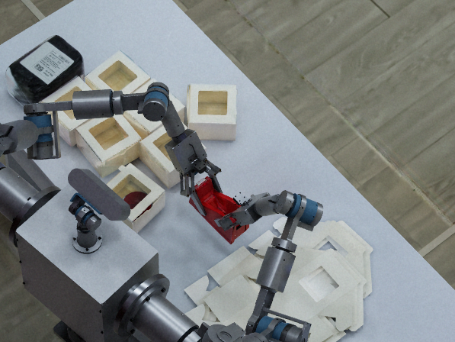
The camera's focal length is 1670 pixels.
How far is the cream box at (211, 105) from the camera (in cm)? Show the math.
Actual size ~ 15.7 cm
Opposite edges: (211, 140), (212, 83)
Apparent size = sqrt((212 - 211)**2 + (140 - 83)**2) = 57 px
Distance = focal length * actual size / apparent size = 1670 * 15.7 / 57 = 460.0 cm
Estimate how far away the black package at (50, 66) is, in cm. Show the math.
Actual size ~ 22.7 cm
Opposite edges: (6, 89), (79, 52)
Apparent size = sqrt((79 - 6)**2 + (89 - 52)**2) = 82 px
Distance = focal length * actual size / apparent size = 1670 * 22.7 / 82 = 462.3 cm
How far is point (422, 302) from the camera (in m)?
4.44
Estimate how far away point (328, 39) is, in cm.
594.0
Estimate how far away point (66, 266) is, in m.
3.68
